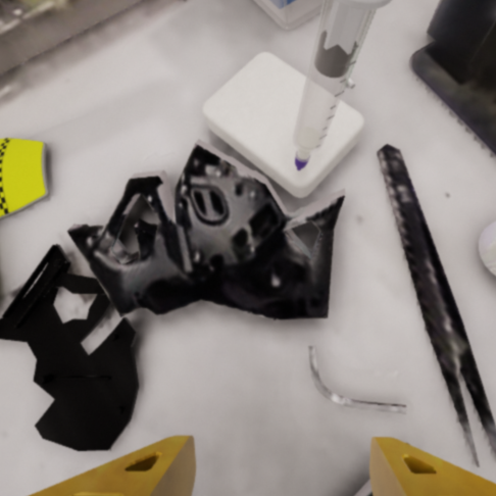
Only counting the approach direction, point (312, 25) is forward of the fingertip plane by 14 cm.
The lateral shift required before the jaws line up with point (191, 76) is 5 cm to the left.
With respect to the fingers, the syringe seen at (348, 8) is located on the right.
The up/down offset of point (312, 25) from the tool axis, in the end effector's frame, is 14 cm up.
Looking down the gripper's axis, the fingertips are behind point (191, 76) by 12 cm.
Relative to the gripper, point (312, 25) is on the right.
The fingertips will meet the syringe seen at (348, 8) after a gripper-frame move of 1 cm to the right, 10 cm up and 1 cm forward.
